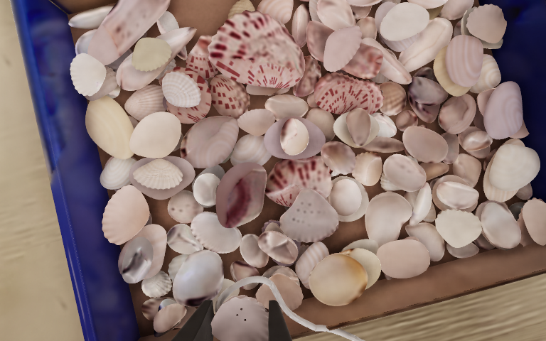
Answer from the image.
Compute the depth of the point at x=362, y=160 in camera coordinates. 0.182 meters
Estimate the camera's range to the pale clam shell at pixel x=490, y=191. 0.174 meters
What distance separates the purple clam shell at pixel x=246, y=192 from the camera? 0.171 meters
